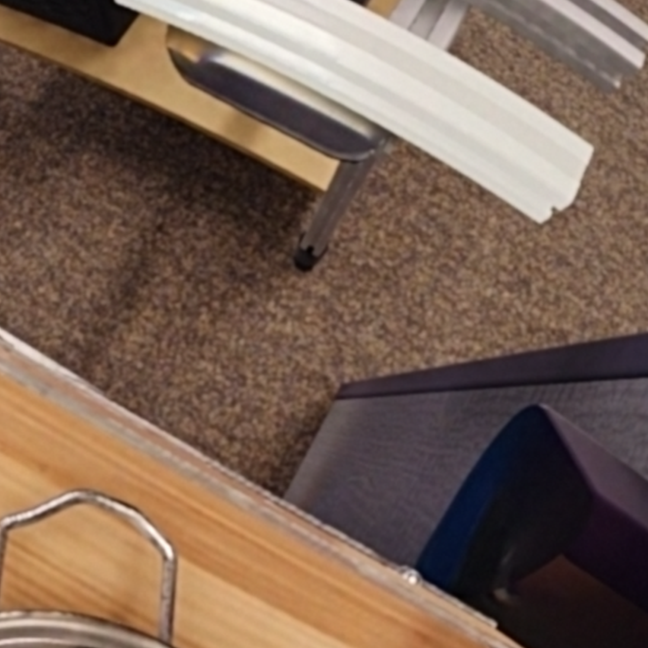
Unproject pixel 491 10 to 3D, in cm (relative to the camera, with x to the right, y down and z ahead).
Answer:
(5.3, -9.6, 19.6)

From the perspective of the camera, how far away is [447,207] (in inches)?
28.97

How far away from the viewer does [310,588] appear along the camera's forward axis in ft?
0.480

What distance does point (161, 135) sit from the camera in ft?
2.295

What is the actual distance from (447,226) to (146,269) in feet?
1.034

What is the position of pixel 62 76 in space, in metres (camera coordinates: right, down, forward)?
(-0.272, -0.282, 0.694)

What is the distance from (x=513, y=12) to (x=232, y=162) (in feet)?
1.767

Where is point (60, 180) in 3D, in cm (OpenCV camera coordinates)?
(-26.5, -15.7, 67.5)

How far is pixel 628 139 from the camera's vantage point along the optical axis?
79.4 cm

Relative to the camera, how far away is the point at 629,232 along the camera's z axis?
77.2cm

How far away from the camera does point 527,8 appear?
187mm

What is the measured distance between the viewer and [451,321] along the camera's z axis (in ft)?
2.349

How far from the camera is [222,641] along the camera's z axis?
14.1 centimetres

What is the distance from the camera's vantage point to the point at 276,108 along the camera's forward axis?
0.183 meters
